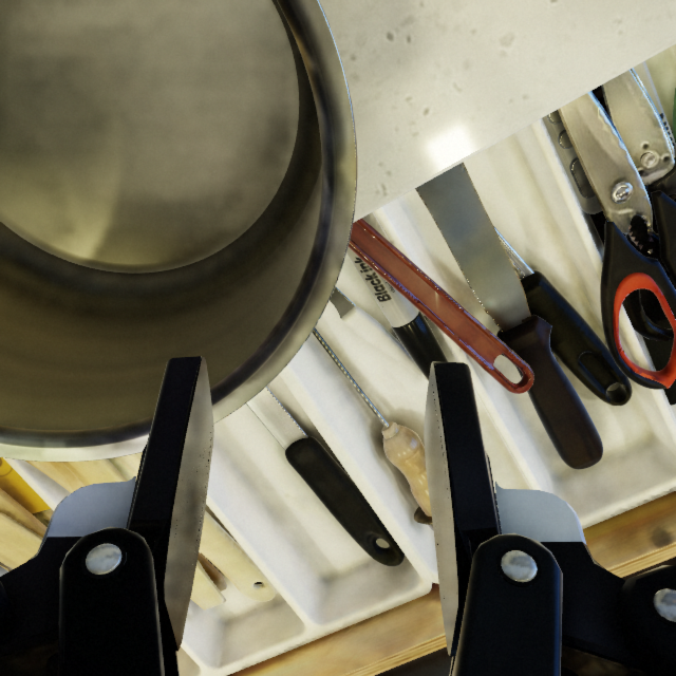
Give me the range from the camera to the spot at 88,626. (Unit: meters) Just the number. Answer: 0.094
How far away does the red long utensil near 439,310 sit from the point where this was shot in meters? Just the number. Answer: 0.433
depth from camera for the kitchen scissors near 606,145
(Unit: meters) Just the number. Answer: 0.393
